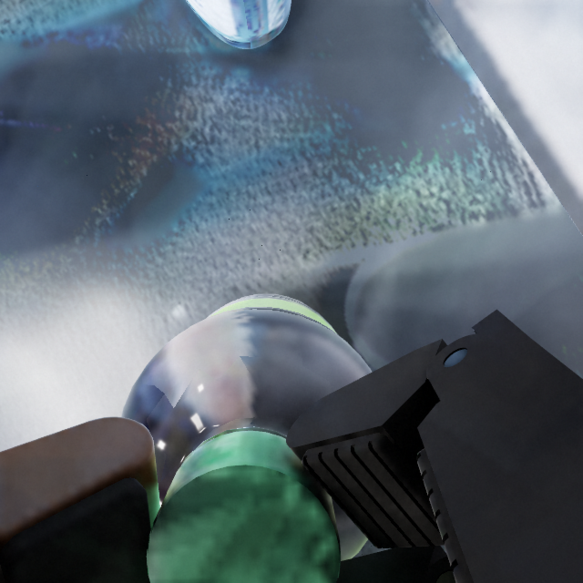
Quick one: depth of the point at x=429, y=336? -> 294 mm
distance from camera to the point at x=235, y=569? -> 96 mm
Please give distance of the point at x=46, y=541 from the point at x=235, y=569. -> 29 mm
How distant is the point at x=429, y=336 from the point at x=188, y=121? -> 155 mm
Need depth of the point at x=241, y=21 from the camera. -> 260 mm
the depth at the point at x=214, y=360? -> 135 mm
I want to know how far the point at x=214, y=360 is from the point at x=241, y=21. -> 179 mm
